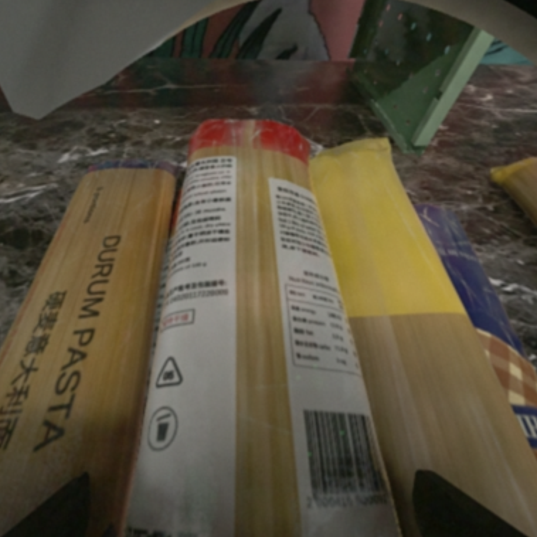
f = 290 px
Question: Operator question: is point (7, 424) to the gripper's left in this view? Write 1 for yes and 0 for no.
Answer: 1

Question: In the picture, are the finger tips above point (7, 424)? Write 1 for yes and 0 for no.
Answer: 0.

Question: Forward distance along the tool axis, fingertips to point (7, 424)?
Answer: 22 mm.

